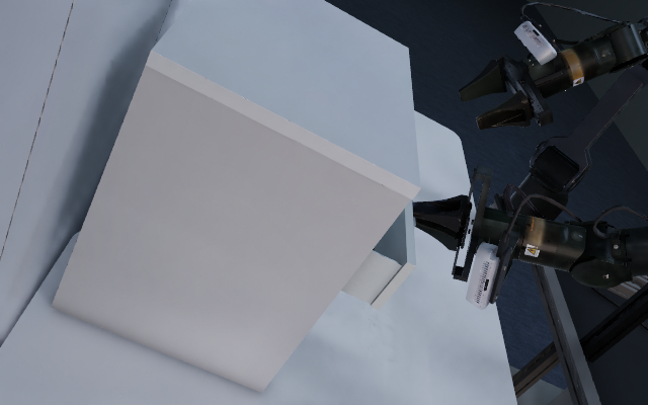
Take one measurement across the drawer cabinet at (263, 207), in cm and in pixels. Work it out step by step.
Actual size ~ 47.0 cm
Edge pixels: (201, 368), (341, 10)
Apparent size = sqrt((341 - 201)**2 + (368 - 10)**2) = 384 px
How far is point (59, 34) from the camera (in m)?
0.347
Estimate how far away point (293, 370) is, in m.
0.804
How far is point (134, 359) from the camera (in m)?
0.702
